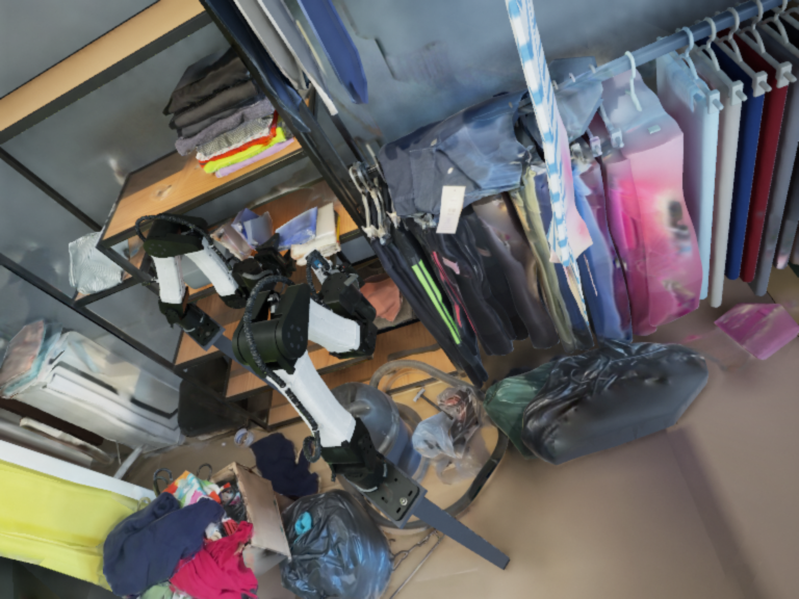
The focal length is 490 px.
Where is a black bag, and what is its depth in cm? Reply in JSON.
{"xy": [624, 385], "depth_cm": 159.4}
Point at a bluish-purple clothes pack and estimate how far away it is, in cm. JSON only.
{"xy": [292, 234], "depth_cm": 142.5}
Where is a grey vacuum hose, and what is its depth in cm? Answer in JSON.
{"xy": [383, 369], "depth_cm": 203.5}
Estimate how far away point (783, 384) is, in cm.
158.0
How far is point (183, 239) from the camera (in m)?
1.144
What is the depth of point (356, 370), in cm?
230.7
